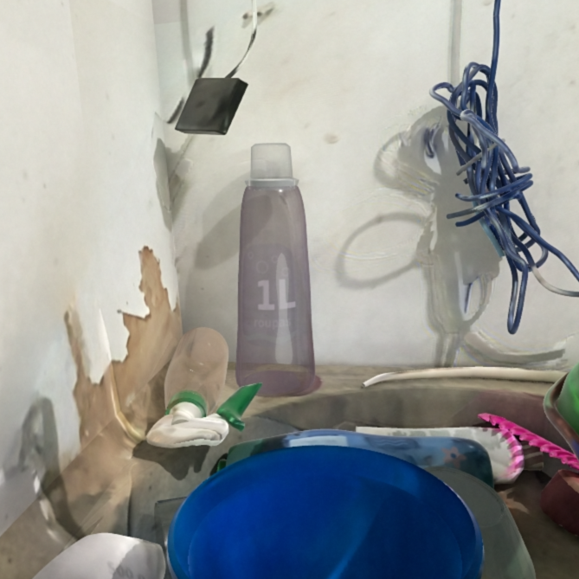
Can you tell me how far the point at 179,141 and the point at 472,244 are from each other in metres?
0.347

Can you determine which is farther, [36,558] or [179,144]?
[179,144]

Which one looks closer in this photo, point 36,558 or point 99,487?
point 36,558

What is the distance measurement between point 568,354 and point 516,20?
351 mm

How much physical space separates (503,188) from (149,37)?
40.3cm

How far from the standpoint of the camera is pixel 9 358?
378 mm

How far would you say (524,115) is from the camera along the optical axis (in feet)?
1.927

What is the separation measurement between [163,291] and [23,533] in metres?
0.317

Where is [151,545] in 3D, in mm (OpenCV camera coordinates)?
(-100, 185, 421)

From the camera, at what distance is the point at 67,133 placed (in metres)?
0.451

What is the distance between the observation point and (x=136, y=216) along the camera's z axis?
583 mm

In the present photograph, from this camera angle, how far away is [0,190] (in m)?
0.369

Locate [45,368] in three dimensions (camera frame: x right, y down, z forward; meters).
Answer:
(-0.178, 0.057, 0.419)

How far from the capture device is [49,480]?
423 mm

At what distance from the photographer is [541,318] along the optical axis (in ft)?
2.081

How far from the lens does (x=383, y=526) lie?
14.85 inches

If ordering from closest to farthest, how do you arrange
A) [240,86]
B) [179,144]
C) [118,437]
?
[118,437] < [240,86] < [179,144]

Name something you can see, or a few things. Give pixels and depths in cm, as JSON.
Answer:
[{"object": "dark grey box", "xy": [219, 105], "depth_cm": 57.0}, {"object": "large translucent purple bottle", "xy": [279, 308], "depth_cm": 60.2}, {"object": "long thin off-white rod", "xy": [513, 372], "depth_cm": 62.7}, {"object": "blue coiled cable", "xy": [483, 175], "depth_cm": 57.0}]
